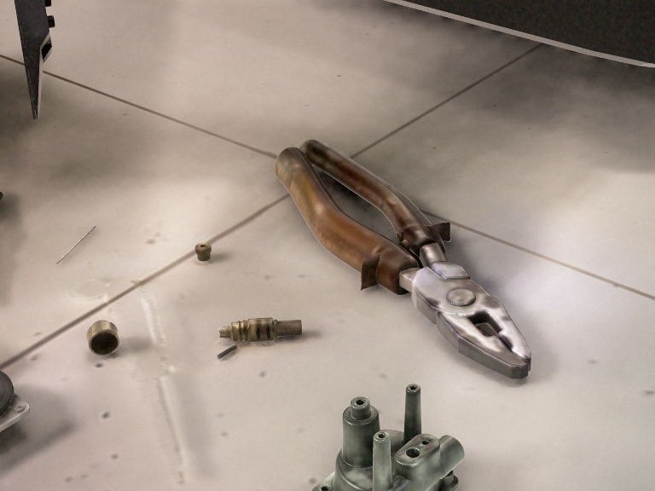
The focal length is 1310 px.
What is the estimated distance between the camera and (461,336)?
536mm

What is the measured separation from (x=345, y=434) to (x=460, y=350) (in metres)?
0.10

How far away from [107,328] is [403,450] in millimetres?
155

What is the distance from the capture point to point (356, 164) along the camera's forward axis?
66.2 centimetres

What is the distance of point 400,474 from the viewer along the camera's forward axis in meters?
0.45

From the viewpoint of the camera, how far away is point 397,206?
0.62 meters

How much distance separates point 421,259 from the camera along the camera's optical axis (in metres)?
0.60

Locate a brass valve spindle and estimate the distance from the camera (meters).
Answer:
(250, 330), 0.555 meters

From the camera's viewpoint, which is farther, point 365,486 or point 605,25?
point 605,25

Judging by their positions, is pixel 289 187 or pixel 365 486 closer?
pixel 365 486

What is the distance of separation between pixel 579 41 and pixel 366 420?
291 millimetres

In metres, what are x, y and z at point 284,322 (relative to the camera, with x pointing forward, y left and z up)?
(0.559, 0.018, -0.033)

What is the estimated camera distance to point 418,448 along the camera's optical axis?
1.499 feet

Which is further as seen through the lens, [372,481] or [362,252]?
[362,252]

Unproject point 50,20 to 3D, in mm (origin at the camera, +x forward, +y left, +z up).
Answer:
(559, 118, 96)

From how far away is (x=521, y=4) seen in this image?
0.68 m

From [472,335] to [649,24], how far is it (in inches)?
7.95

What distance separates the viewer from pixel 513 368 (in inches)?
20.54

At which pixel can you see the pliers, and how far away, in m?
(499, 343), 0.534 m
